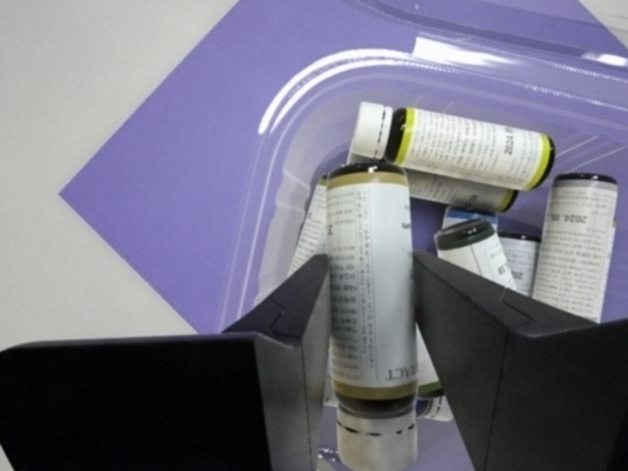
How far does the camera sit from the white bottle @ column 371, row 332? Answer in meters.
Looks like 0.091m.

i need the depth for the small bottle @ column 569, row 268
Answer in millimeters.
The small bottle @ column 569, row 268 sits about 145mm away.

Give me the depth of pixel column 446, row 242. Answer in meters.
Its depth is about 0.144m.

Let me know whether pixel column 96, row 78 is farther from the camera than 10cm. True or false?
true

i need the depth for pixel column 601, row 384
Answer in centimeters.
I'd estimate 4.1cm.

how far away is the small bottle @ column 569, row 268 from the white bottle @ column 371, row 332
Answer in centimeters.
10.4cm or so.

